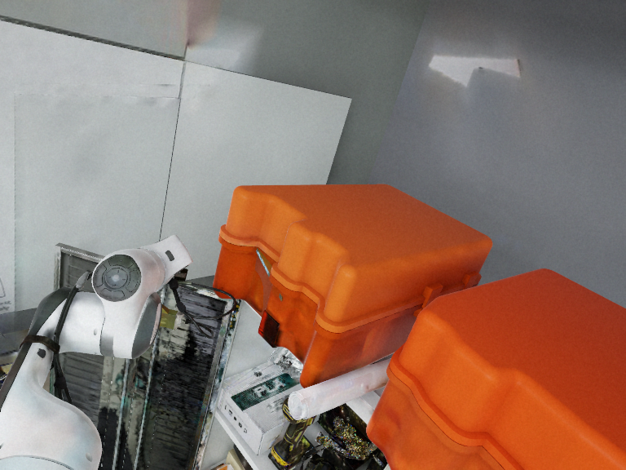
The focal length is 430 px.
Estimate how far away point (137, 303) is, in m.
0.661
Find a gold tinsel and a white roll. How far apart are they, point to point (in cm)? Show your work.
Gold tinsel: pixel (335, 439), depth ≈ 103.3 cm
White roll: pixel (357, 379), depth ≈ 71.7 cm
Gap in the image plane ≈ 25.3 cm
Depth gap = 103.3 − 71.7 = 31.6 cm
Distance = √(gap in the image plane² + depth gap²) = √(25.3² + 31.6²) = 40.5 cm
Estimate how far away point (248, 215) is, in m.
0.806
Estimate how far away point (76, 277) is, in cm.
100.9
